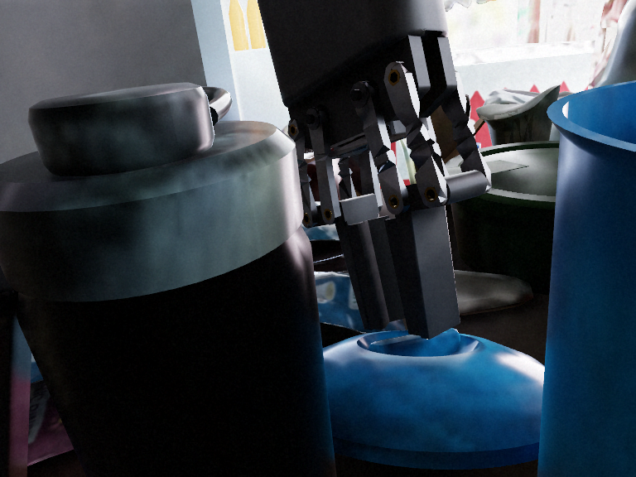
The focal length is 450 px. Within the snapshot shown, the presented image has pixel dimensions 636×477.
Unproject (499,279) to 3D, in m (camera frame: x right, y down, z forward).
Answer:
(0.142, 0.032, 0.350)

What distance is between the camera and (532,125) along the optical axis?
476 millimetres

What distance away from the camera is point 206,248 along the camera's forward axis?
0.09m

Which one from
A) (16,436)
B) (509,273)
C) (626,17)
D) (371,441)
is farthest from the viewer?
(626,17)

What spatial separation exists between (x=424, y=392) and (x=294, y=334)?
84 millimetres

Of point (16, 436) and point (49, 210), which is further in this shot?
point (16, 436)

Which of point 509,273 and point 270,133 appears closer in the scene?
point 270,133

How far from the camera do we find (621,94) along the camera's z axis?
0.12 m

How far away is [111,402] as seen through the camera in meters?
0.09

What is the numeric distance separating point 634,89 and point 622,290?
83 mm

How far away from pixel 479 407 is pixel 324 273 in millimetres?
159

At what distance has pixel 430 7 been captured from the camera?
0.17 m

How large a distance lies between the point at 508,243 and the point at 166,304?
12.15 inches

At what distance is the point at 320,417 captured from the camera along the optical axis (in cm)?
12.6

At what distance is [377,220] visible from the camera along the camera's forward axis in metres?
0.23

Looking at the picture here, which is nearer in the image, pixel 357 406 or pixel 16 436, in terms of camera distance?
pixel 16 436

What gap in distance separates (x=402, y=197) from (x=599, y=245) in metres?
0.11

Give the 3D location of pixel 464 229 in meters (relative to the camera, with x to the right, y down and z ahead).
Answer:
(0.125, -0.007, 0.380)

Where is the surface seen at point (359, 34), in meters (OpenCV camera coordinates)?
(0.016, -0.080, 0.174)

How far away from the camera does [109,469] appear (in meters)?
0.10

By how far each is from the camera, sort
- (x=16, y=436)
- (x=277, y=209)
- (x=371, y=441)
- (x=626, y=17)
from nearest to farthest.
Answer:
(x=277, y=209) → (x=16, y=436) → (x=371, y=441) → (x=626, y=17)

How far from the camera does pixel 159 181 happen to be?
79 millimetres

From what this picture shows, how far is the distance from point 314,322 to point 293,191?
1.43 inches
